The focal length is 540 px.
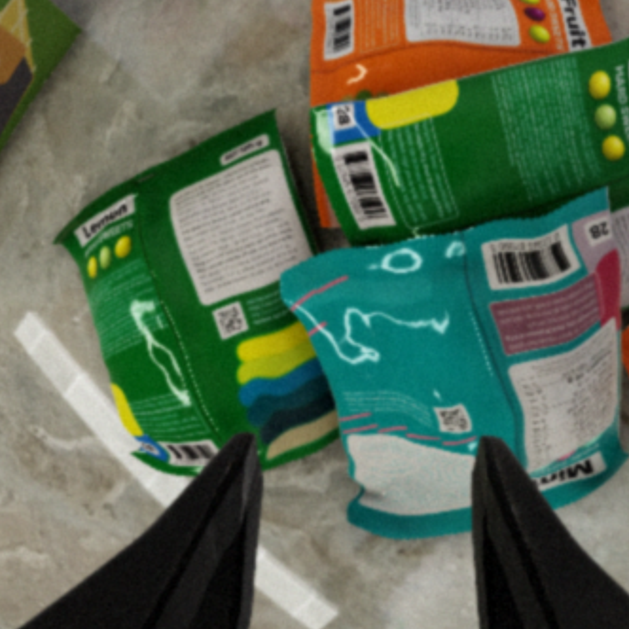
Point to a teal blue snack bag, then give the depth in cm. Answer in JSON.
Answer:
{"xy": [482, 300], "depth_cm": 17.9}

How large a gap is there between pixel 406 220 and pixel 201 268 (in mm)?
92

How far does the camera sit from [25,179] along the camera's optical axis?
0.294 m

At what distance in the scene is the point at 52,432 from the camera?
0.947ft

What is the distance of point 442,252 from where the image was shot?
19.0 cm

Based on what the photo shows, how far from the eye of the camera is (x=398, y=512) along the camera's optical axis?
23.5 centimetres

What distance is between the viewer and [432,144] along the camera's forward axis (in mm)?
187

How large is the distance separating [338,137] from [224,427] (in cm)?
13.0

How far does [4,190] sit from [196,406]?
0.192m

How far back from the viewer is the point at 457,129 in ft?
0.605

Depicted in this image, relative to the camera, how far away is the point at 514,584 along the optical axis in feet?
0.217

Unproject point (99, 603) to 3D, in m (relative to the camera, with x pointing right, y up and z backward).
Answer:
(-0.026, -0.035, -0.056)

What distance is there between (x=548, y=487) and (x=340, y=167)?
6.76 inches

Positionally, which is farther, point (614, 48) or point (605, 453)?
point (605, 453)

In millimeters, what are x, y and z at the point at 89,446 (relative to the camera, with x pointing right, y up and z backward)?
(-126, -77, -284)

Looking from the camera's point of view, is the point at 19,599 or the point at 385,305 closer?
the point at 385,305

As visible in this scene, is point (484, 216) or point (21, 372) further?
point (21, 372)

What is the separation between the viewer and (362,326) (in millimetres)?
204
